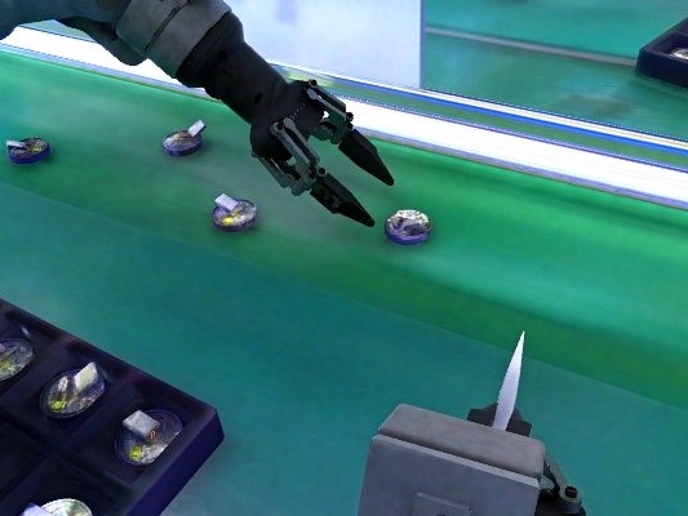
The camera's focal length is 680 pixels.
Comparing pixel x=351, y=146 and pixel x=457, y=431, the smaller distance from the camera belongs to pixel x=457, y=431.
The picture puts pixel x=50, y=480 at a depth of 433 millimetres.
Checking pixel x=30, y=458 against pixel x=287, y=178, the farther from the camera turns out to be pixel x=287, y=178.
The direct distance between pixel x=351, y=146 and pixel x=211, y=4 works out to 167 millimetres.
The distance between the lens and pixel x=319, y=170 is 552 millimetres.
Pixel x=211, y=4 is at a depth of 528 millimetres.
